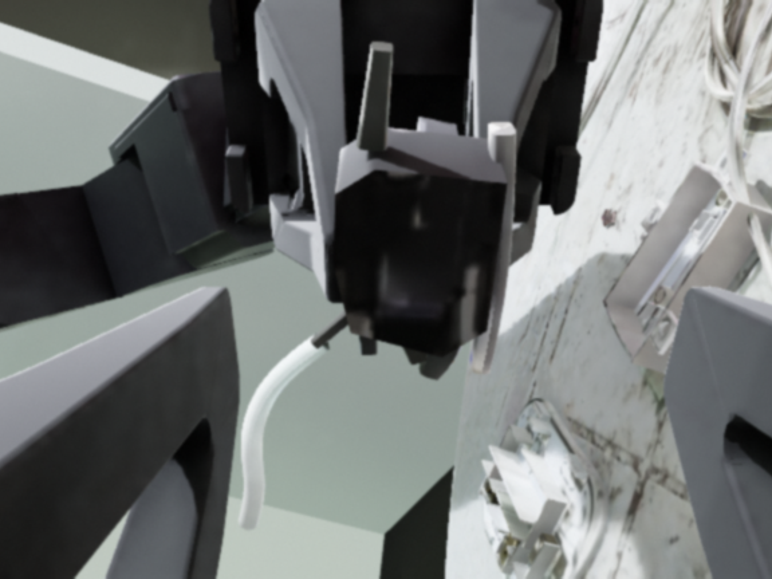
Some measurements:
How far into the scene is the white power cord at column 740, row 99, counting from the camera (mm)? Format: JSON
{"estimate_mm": 261}
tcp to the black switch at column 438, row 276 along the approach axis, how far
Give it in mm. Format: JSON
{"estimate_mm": 39}
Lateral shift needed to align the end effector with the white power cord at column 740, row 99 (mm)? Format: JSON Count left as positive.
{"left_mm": -115}
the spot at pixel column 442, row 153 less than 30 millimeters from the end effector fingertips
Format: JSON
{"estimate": false}
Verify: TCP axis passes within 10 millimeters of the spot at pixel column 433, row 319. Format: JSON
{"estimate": false}
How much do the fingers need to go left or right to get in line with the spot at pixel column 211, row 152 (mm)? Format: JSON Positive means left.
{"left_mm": 102}
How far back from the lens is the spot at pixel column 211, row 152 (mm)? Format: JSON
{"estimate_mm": 438}
